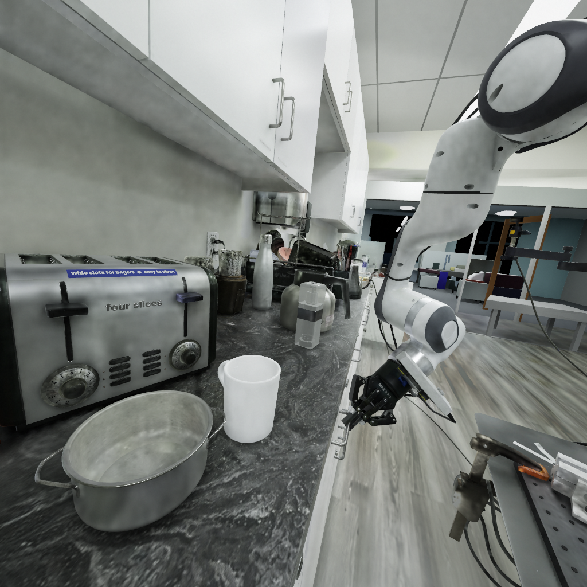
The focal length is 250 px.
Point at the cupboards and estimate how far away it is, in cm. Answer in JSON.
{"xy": [220, 69], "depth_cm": 43.8}
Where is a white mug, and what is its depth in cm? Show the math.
Location: (252, 414)
Edges: (223, 398), (276, 398)
Apparent size = 276 - 223 = 53 px
Real size ≈ 6.6 cm
Distance = focal length * real size / apparent size = 250 * 6.6 / 53 = 31.1 cm
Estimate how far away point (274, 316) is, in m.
0.82
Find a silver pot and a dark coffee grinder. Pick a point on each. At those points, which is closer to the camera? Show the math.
Silver pot: at (167, 435), depth ≈ 29.9 cm
Dark coffee grinder: at (236, 287), depth ≈ 77.1 cm
Comparison: 29.9 < 77.1
Closer to the camera: silver pot
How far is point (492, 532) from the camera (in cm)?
104.8
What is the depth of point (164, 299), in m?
0.36
